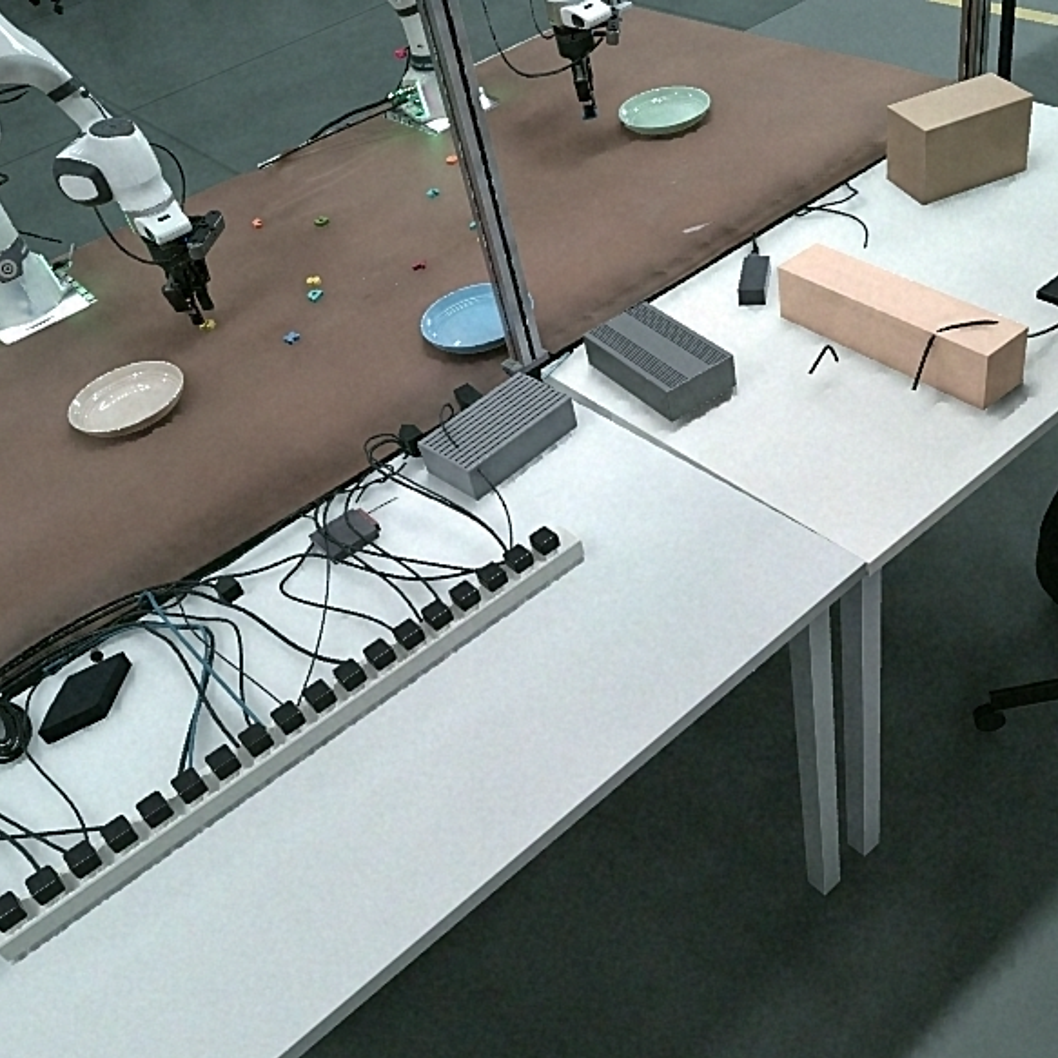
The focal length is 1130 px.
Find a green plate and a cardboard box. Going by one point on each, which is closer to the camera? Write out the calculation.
Green plate: pixel (672, 117), depth ≈ 244.3 cm
Cardboard box: pixel (977, 115), depth ≈ 196.2 cm
Compare the depths: 196.2 < 244.3
Answer: cardboard box
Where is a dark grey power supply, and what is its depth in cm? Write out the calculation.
Location: (646, 367)
Opposite edges: (634, 395), (684, 324)
Size in the image = √((684 − 634)² + (395 − 324)²) = 87 px
True size ≈ 14.2 cm
Distance from the camera = focal length × true size / size in the image = 1130 × 14.2 / 87 = 184.4 cm
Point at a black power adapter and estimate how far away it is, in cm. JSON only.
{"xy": [77, 714], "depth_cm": 142.9}
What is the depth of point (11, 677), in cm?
151.3
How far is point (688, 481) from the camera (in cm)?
160.7
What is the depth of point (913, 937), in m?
1.857
